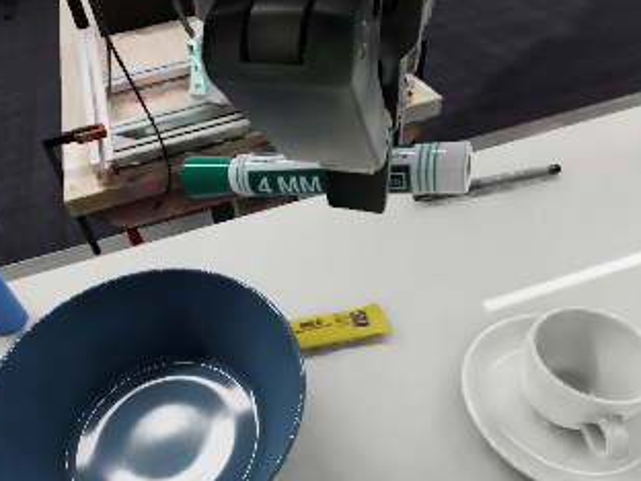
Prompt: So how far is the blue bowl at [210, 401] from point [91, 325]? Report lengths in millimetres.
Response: 92

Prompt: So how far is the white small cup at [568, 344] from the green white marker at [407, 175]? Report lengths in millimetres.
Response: 190

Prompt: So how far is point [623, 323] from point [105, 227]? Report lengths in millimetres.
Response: 1811

